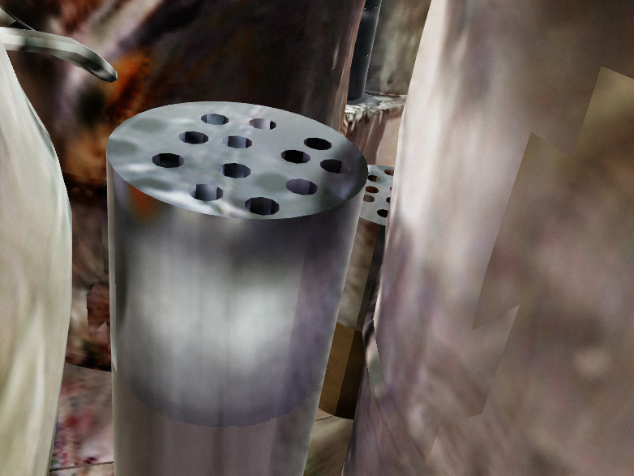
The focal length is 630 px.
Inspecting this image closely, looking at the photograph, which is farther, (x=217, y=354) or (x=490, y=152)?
(x=217, y=354)

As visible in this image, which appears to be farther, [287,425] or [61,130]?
[61,130]

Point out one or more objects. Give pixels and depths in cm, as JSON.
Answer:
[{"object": "perforated grey cylinder", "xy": [238, 186], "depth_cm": 22.5}]

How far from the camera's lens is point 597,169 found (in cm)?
17.0

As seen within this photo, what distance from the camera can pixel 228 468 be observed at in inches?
10.90

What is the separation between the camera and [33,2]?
0.37 m

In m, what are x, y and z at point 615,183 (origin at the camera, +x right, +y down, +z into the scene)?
(0.078, -0.014, 0.167)

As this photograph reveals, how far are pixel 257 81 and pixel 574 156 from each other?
28.6 centimetres

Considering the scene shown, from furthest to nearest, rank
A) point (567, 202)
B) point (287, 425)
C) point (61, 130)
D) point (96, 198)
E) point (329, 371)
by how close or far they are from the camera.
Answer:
point (329, 371) → point (96, 198) → point (61, 130) → point (287, 425) → point (567, 202)

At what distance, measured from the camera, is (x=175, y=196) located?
212 mm

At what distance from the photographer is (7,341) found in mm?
150

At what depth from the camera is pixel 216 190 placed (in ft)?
0.73

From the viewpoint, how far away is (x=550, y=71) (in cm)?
17.6

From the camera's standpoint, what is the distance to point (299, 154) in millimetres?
258

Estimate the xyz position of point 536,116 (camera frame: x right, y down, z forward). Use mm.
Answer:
(63, -35, 184)

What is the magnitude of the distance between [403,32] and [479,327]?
1.06 m

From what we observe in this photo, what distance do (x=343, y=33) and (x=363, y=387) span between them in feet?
0.89

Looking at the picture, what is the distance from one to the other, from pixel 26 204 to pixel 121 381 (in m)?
0.13
